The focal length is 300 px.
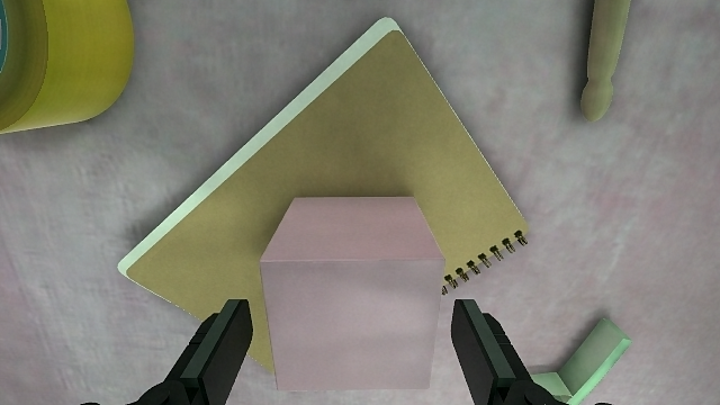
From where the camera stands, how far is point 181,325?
221mm

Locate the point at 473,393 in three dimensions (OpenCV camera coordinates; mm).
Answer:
(39, 66, 104)

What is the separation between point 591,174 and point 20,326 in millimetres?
405

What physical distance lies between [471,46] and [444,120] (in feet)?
0.129

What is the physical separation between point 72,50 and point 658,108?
285mm

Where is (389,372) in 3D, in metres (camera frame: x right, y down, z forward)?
(0.013, 0.074, 0.130)

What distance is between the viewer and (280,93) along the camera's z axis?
161 mm

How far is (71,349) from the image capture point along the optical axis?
22.9 cm

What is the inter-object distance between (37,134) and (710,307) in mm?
454

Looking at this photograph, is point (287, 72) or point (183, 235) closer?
point (287, 72)

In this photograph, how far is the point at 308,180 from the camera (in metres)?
0.169

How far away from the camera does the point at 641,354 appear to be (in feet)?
0.771

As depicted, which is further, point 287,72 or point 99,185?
point 99,185

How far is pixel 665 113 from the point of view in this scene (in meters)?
0.166

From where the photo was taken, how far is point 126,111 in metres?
0.164

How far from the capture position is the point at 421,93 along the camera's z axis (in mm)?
152

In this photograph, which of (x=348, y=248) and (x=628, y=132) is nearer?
(x=348, y=248)
